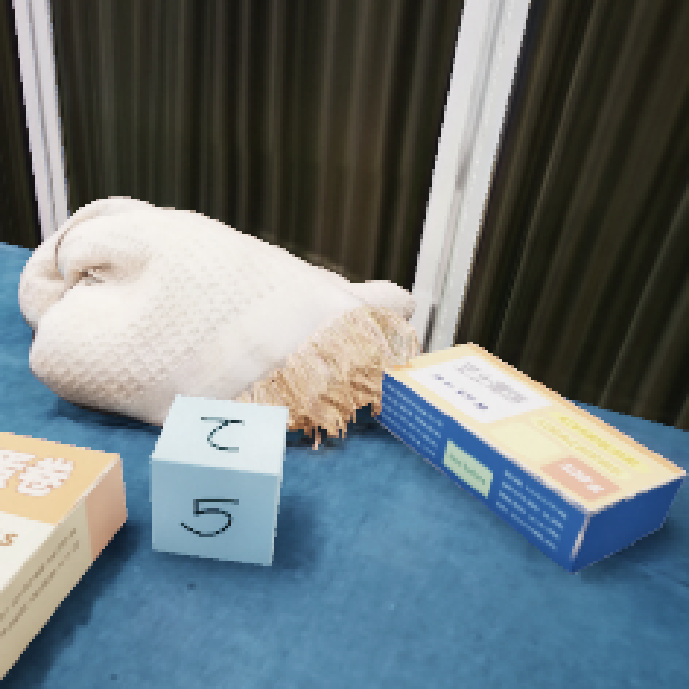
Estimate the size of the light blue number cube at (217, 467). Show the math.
Real size ≈ 9.5 cm
Edges: (207, 556), (225, 400)
Size in pixels = √((225 − 207)² + (556 − 400)²) = 157 px
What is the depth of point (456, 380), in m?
0.519
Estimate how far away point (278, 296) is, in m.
0.516
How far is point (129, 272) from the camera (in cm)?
53.6
